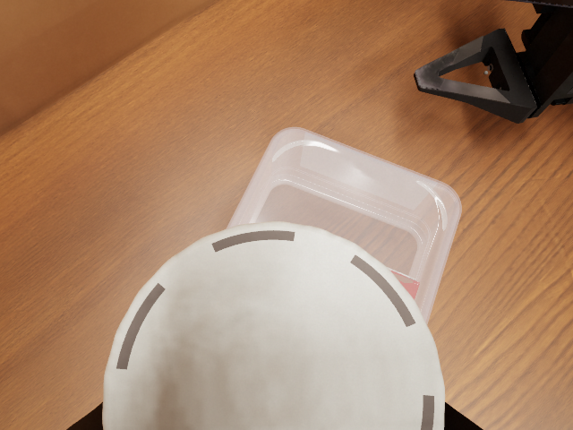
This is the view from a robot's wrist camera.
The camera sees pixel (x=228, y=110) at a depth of thirty-eight centimetres.
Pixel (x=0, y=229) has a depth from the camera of thirty-three centimetres.
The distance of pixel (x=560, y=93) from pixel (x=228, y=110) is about twenty-four centimetres.
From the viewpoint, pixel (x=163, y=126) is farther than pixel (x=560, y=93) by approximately eight centimetres.
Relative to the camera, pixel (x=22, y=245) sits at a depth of thirty-two centimetres.
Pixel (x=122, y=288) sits thirty-two centimetres from the camera.
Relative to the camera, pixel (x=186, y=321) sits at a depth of five centimetres.
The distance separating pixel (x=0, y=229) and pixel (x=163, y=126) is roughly fifteen centimetres.
